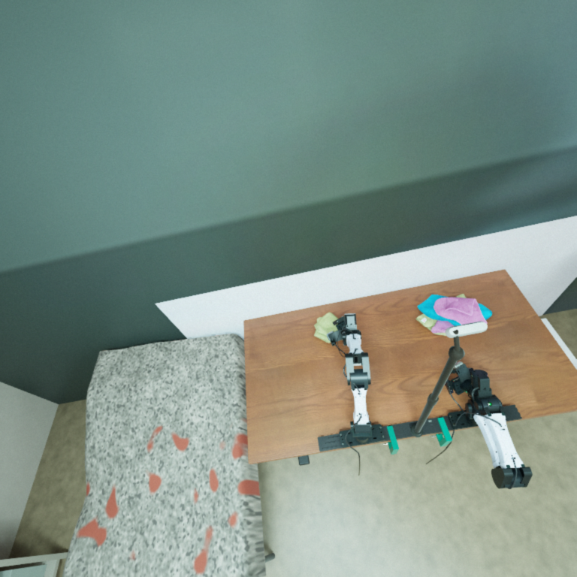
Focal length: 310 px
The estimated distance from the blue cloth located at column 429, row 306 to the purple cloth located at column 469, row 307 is 0.20 m.
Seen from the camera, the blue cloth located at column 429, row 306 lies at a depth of 1.77 m.
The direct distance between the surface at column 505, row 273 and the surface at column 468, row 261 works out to 0.28 m.
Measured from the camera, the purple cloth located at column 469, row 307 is 1.67 m away.
